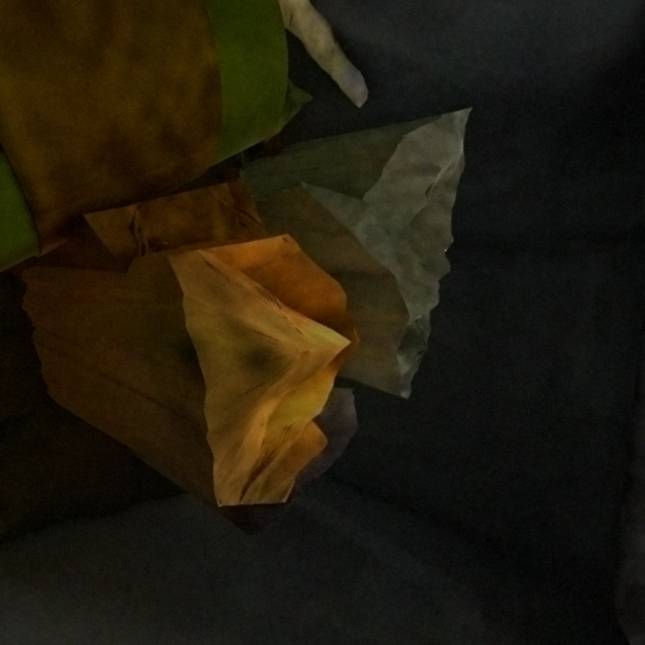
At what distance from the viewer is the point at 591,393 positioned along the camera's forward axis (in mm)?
272

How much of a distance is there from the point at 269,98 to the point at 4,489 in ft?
0.57

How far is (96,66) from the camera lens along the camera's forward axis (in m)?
0.07

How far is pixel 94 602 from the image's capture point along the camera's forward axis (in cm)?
12.6

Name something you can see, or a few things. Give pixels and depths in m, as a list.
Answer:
- crumpled orange-brown paper (228, 390): 0.068 m

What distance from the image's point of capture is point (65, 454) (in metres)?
0.15

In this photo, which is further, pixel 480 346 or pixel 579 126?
pixel 480 346

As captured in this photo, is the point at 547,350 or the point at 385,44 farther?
the point at 547,350

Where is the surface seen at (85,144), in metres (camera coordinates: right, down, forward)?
(-0.048, -0.036, 0.072)

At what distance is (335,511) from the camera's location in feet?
0.86

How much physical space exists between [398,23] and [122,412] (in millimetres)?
170

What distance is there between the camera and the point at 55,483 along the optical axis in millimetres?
149

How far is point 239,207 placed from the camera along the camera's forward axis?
123 millimetres

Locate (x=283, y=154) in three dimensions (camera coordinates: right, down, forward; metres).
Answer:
(-0.019, -0.081, 0.172)

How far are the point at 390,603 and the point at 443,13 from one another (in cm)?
25.9

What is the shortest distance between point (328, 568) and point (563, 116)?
0.855 feet

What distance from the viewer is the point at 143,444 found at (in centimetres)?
9.7

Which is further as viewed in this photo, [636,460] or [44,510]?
[636,460]
